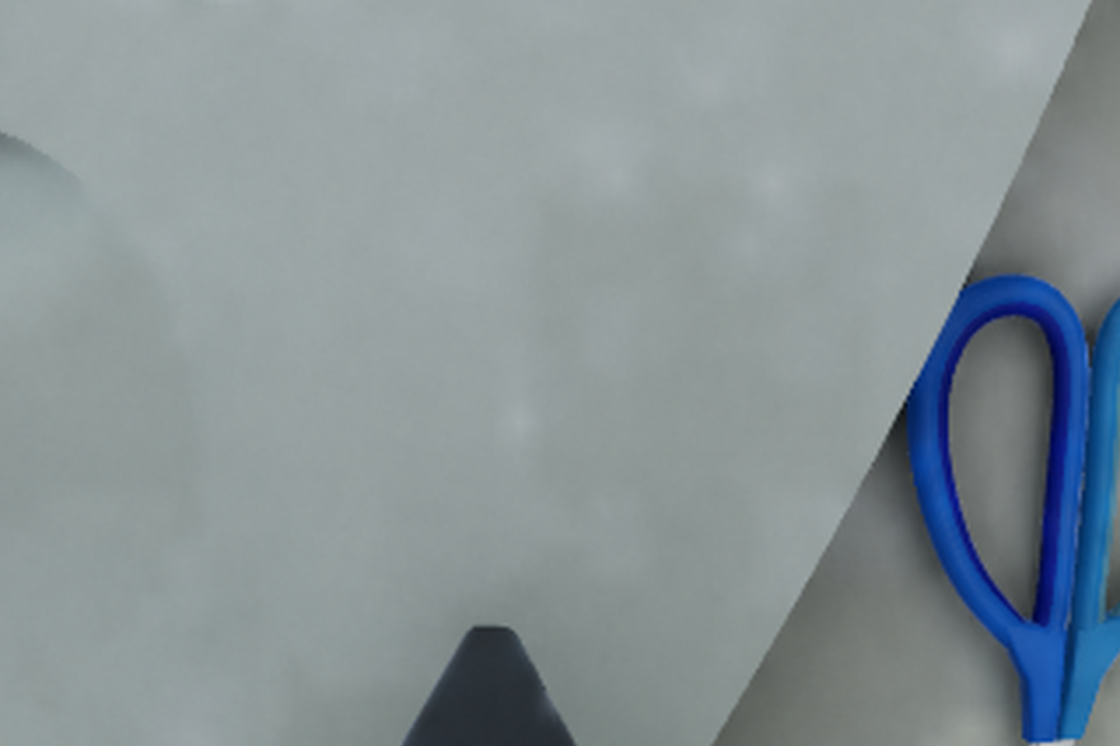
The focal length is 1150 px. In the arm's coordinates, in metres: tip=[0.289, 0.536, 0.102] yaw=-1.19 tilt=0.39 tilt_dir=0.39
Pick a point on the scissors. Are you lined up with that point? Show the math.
Scissors: at (1079, 621)
Spot straight below the gripper: (494, 584)
Gap right in the picture ≈ 0.103 m
Gap up in the picture ≈ -0.021 m
Picture right, in the arm's axes = (cos(yaw), sin(yaw)) = (cos(-1.19), sin(-1.19)) = (0.372, -0.928)
Picture up, in the arm's axes = (-sin(yaw), cos(yaw)) = (0.928, 0.372)
Move = gap right * picture right + gap up * picture up = 0.103 * (0.372, -0.928) + (-0.021) * (0.928, 0.372) = (0.019, -0.103) m
Goal = tip + move = (0.289, 0.536) + (0.019, -0.103) = (0.308, 0.433) m
Length of the move = sqrt(0.019^2 + (-0.103)^2) = 0.105 m
Lined up (within 0.02 m)? 0.105 >= 0.02, so no
